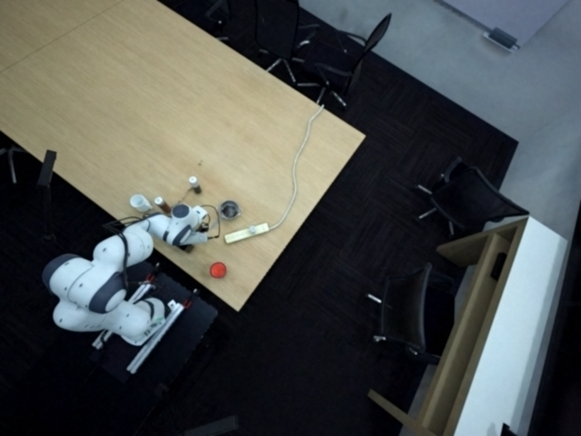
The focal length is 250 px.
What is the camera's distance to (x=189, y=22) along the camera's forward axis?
206.6 centimetres

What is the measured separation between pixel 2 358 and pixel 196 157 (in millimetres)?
2012

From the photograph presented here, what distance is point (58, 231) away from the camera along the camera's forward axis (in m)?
2.116

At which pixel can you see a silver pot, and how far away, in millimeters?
(231,204), 1600 millimeters

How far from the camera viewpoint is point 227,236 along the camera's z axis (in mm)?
1518

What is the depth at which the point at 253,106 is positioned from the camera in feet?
6.160

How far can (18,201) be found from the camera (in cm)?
215.2

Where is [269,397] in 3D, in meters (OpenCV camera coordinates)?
(-0.162, 1.375, 1.930)

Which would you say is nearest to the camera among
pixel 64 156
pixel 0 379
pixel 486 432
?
pixel 486 432

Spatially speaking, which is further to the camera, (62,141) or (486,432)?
(62,141)

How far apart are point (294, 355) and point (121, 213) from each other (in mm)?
1639

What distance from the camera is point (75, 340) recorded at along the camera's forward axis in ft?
4.175

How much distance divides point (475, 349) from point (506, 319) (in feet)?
0.826

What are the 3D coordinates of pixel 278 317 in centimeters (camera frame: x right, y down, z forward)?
(-9.8, 83.7, 212.2)

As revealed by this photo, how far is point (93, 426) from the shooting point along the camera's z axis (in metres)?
1.175

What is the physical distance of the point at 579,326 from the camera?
48.23 inches

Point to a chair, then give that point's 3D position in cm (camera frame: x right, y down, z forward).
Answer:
[456,190], at (135.4, -22.8, 205.2)

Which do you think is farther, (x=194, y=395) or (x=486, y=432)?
(x=194, y=395)

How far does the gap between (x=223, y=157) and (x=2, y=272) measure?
6.556 ft

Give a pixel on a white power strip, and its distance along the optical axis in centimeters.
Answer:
[241, 233], 153.6 centimeters
